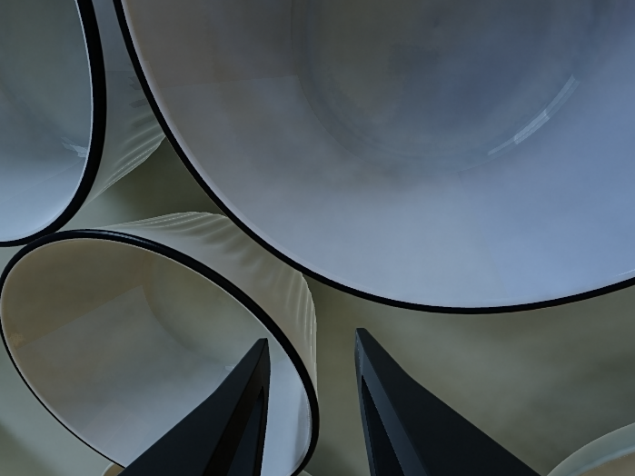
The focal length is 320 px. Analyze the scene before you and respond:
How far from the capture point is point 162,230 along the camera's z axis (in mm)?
93

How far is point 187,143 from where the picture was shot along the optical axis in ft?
0.210

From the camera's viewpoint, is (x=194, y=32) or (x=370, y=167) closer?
(x=194, y=32)

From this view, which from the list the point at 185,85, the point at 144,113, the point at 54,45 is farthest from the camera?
the point at 54,45

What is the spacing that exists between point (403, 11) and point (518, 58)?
1.39 inches

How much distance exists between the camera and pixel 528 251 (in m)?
0.069

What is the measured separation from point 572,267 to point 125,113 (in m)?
0.104

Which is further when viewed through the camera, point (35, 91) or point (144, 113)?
point (35, 91)

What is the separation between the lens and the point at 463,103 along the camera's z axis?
9.8cm

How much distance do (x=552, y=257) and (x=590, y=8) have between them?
0.227 ft

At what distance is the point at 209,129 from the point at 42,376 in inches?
4.89

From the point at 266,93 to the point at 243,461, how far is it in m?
0.100

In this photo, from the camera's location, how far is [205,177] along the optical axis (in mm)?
65

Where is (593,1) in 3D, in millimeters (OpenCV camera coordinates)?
(71, -61, 80)

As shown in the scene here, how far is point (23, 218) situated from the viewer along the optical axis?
0.329 feet

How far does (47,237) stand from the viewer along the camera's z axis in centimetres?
8.7

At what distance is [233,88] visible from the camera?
0.077 metres

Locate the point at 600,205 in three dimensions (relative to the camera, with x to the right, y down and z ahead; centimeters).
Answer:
(5.9, -0.7, 6.6)

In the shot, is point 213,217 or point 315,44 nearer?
point 315,44

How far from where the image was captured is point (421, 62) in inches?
3.73

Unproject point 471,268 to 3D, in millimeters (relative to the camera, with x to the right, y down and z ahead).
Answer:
(34, 7, 70)

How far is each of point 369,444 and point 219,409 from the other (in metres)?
0.046

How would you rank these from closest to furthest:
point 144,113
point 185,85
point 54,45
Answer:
point 185,85
point 144,113
point 54,45
